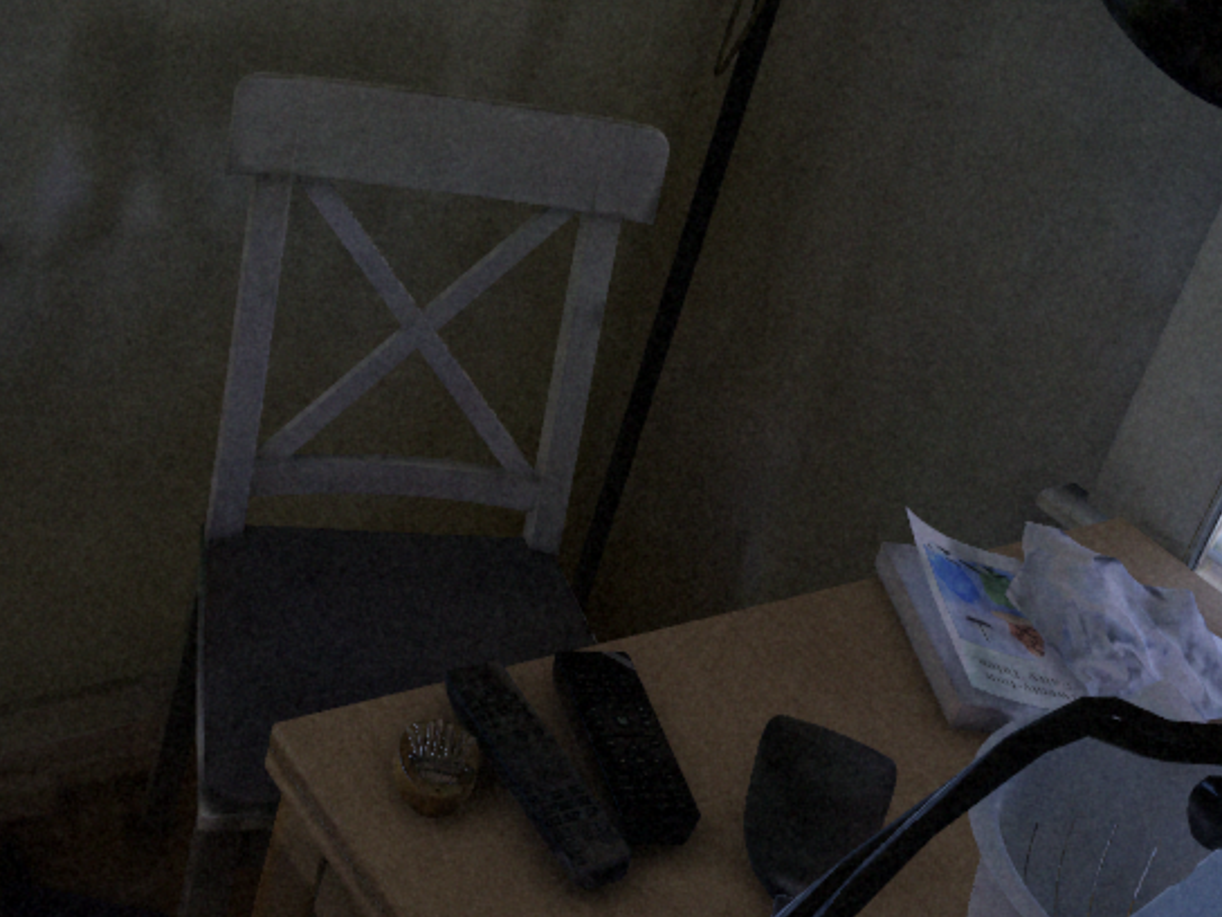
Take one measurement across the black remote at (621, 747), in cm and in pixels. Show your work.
Actual size ~ 5.8 cm
Edges: (584, 764), (662, 729)
Size in pixels = sqrt((662 - 584)**2 + (764 - 729)**2) = 85 px
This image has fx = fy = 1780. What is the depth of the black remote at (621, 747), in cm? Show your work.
Depth = focal length * actual size / size in pixels = 1780 * 5.8 / 85 = 121.5 cm
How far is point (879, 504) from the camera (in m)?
2.013
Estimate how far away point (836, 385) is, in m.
2.056
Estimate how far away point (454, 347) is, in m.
2.196
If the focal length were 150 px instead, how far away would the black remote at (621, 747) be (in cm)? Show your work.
Depth = focal length * actual size / size in pixels = 150 * 5.8 / 85 = 10.2 cm
